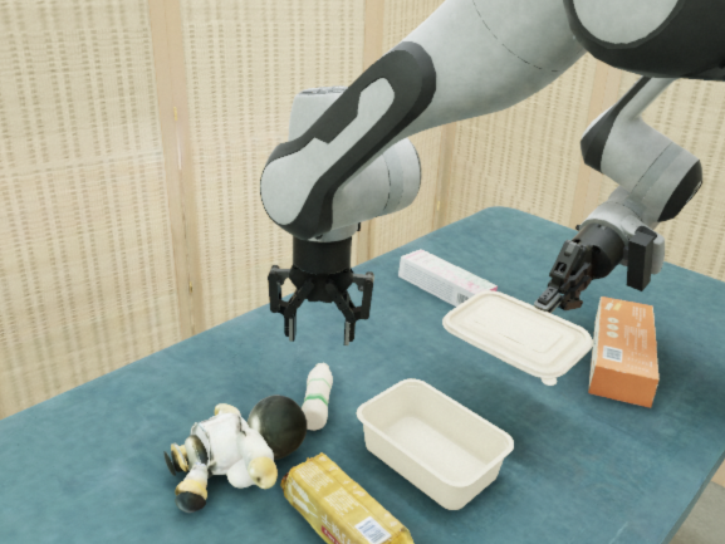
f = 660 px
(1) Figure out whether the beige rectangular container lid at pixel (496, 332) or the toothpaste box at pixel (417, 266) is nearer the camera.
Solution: The beige rectangular container lid.
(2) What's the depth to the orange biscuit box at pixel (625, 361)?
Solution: 100.1 centimeters.
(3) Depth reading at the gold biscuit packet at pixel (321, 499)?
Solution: 74.3 centimeters.
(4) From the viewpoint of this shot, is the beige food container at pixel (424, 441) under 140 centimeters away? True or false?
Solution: True.
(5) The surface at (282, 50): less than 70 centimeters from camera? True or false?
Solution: False.
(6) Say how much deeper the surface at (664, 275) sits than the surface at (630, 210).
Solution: 35.9 centimeters.
